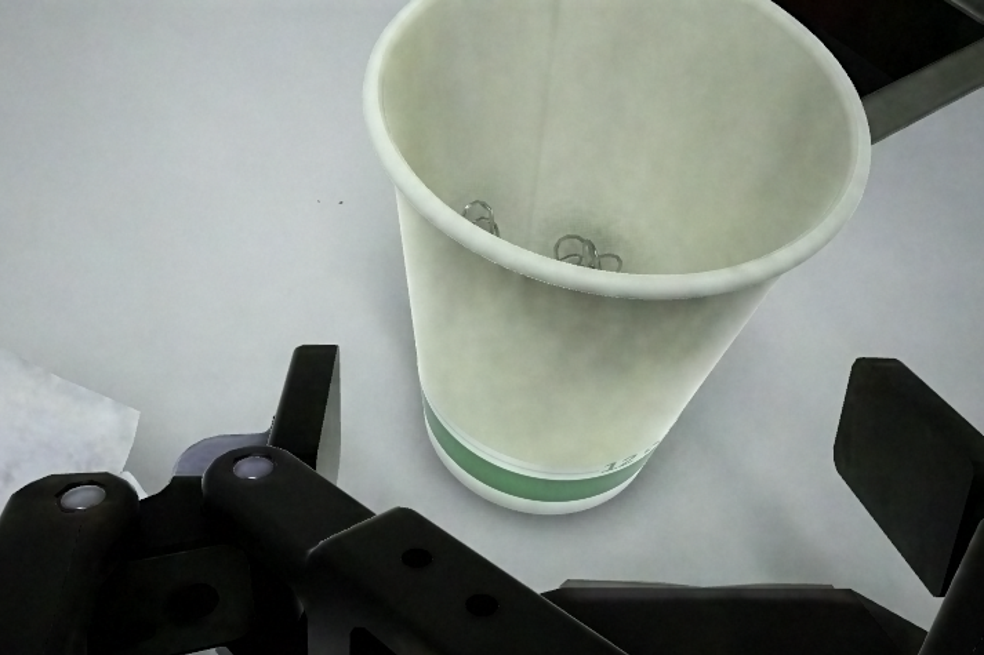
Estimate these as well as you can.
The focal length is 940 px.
**Question:** Horizontal and vertical move so the jaws point at the spot at pixel <442, 35>? Use m. Round it.
**Answer:** 0.02 m to the left; 0.05 m up.

**Question:** Distance between end-effector fingertips and the paper clips at <596, 265>? Use m. Round it.
**Answer:** Approximately 0.07 m.

**Question:** To line the tool tip up with the spot at pixel <900, 18>, do you move up or down in the image?
**Answer:** Up.

**Question:** Depth of the spot at pixel <442, 35> from the viewer? Use m. Round it.
**Answer:** Approximately 0.19 m.

